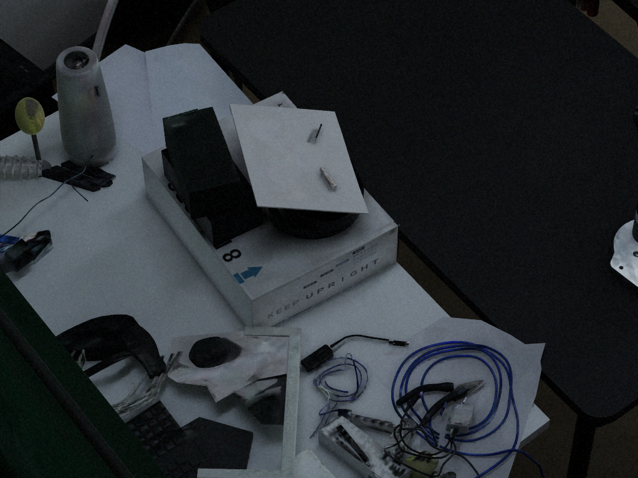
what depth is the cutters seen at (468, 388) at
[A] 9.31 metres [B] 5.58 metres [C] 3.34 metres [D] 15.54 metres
C
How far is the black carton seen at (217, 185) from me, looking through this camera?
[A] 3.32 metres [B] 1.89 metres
A
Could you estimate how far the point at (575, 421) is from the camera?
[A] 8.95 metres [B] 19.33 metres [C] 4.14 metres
C
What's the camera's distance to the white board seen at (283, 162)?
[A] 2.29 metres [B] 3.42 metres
B
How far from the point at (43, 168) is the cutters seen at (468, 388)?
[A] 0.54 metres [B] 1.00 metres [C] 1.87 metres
B
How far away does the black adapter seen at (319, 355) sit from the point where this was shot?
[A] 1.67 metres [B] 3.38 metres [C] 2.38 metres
B
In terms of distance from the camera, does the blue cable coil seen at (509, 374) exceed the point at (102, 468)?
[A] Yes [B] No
A
